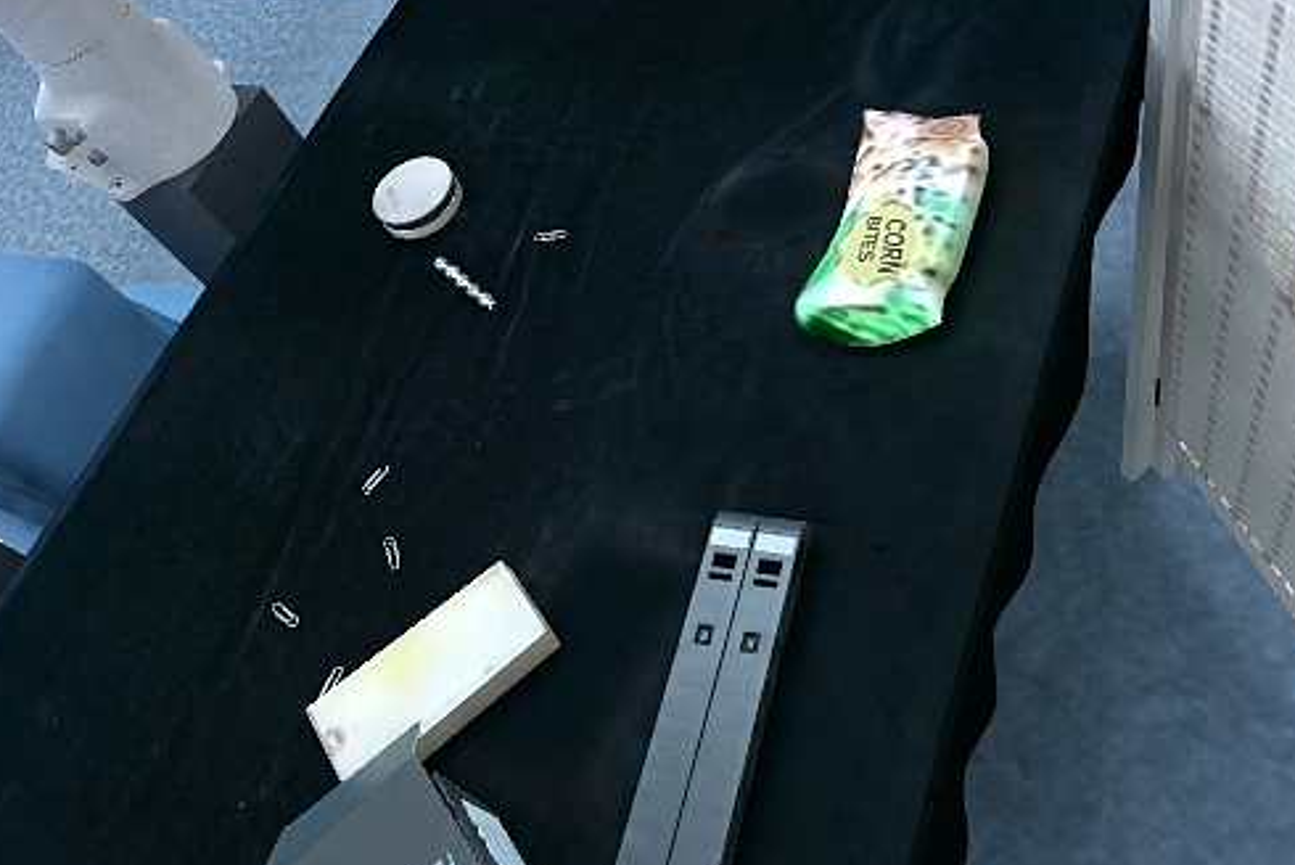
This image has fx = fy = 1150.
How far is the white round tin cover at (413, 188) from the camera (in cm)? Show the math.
Actual span ≈ 7.1 cm
Edges: (383, 219), (441, 161)
Span in pixels = √((441 − 383)² + (219 − 161)²) = 82 px
Distance from the camera = focal length × actual span / span in pixels = 1150 × 7.1 / 82 = 99.6 cm
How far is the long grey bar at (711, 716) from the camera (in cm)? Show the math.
Actual span ≈ 6.2 cm
Edges: (660, 701), (763, 731)
Span in pixels = √((763 − 660)² + (731 − 701)²) = 107 px
Distance from the camera = focal length × actual span / span in pixels = 1150 × 6.2 / 107 = 66.6 cm
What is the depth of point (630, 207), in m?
0.930
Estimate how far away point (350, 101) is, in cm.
111.8
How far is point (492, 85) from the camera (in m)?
1.068
